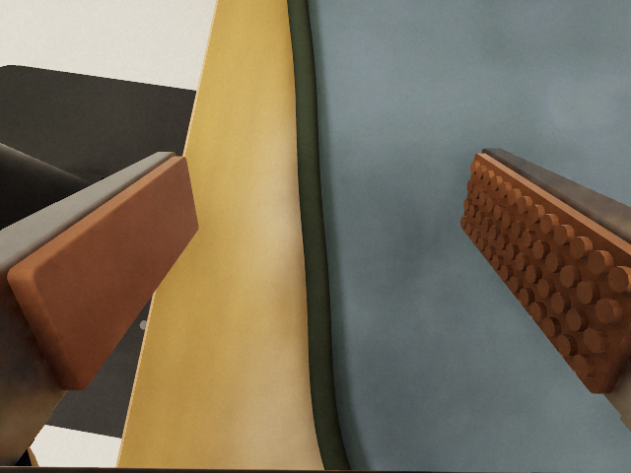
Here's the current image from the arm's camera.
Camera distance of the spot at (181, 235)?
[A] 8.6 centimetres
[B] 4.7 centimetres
A
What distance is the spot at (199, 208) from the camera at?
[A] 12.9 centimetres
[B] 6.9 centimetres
A
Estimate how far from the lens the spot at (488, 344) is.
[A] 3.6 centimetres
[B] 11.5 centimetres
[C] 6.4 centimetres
B
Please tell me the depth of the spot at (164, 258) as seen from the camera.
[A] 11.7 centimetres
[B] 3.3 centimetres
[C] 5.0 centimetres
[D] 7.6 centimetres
D
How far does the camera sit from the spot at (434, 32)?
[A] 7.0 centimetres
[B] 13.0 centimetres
B
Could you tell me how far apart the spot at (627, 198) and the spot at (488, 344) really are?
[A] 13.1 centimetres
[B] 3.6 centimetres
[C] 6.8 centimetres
C
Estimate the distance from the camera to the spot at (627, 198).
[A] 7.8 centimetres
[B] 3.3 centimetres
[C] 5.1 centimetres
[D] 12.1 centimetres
D
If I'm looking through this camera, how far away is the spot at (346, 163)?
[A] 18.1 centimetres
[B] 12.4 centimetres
B
